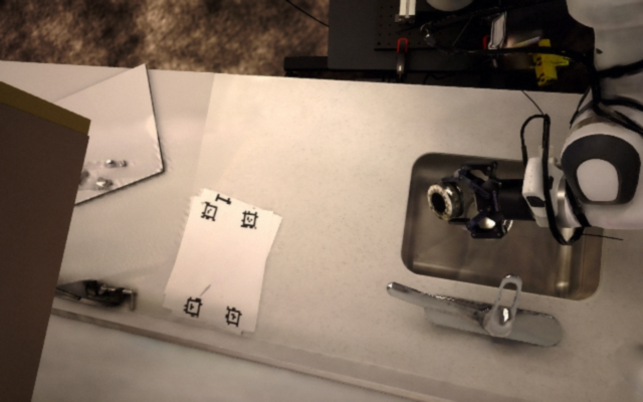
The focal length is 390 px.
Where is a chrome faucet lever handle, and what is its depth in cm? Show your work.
Pixel: (495, 321)
Opposite edges: (494, 300), (516, 310)
Apparent size = sqrt((516 - 494)**2 + (310 - 300)**2) = 24 px
True size ~ 3.9 cm
Depth = focal length * true size / apparent size = 390 * 3.9 / 24 = 63.4 cm
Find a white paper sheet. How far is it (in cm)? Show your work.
Pixel: (234, 236)
Opposite edges: (207, 322), (231, 205)
Apparent size = sqrt((231 - 207)**2 + (322 - 205)**2) = 119 px
True size ~ 27.6 cm
Depth = focal length * true size / apparent size = 390 * 27.6 / 119 = 90.5 cm
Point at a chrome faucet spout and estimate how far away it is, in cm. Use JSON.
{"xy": [427, 303], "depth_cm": 68.5}
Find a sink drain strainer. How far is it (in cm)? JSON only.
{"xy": [443, 202], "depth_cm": 75.2}
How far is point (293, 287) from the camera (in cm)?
86.8
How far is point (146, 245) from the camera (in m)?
0.960
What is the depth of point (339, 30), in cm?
108.2
